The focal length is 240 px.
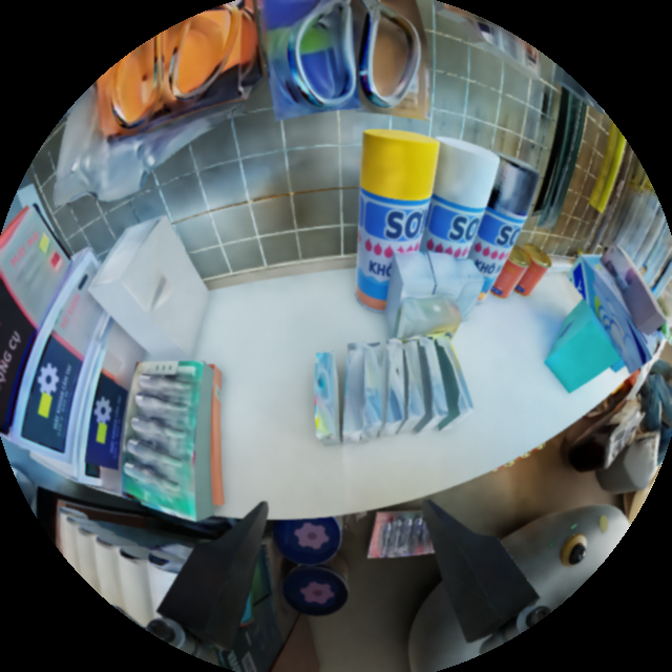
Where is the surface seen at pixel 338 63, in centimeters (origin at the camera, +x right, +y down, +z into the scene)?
(0.2, -20.0, 9.5)

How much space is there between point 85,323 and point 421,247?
1.243 ft

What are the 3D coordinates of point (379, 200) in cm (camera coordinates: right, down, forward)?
(3.6, -11.2, 17.5)

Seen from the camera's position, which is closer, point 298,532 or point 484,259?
point 484,259

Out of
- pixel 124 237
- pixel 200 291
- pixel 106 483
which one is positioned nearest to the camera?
pixel 106 483

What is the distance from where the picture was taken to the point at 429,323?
19.7 centimetres

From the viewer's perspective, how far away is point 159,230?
0.20m

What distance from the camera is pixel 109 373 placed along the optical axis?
0.19 meters

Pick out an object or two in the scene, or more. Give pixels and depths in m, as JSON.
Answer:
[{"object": "spray can", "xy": [389, 215], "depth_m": 0.183}, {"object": "green blister card", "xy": [161, 465], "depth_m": 0.146}, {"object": "white carton", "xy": [143, 301], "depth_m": 0.176}, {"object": "translucent case", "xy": [428, 313], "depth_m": 0.201}]

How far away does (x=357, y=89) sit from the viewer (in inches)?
4.48

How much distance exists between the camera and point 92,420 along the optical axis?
0.478ft

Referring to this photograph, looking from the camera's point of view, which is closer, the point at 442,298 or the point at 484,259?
the point at 442,298

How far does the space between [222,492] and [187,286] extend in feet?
0.78

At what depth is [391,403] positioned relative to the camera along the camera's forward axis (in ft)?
0.56

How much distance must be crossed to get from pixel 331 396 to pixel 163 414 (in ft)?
0.51

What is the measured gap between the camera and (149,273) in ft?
0.61

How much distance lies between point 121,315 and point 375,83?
1.011 feet

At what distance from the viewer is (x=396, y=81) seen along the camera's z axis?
0.360 ft
